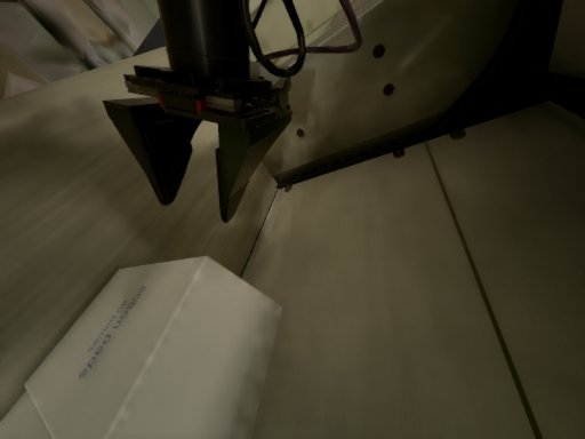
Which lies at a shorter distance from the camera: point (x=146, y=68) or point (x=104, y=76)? point (x=146, y=68)
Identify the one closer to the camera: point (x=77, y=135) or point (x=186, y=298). point (x=186, y=298)
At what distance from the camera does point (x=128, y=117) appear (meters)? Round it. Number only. 0.14
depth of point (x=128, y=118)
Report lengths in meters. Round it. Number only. 0.14
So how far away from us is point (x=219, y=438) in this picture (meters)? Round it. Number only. 0.11
